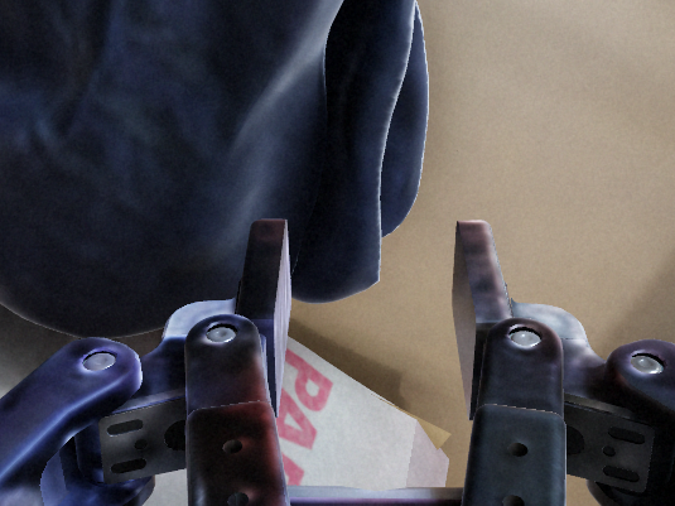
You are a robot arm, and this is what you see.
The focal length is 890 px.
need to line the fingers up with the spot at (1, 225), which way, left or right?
Left
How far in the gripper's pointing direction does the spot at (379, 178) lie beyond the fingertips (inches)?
1.8 in
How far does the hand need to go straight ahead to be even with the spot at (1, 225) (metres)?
0.008 m
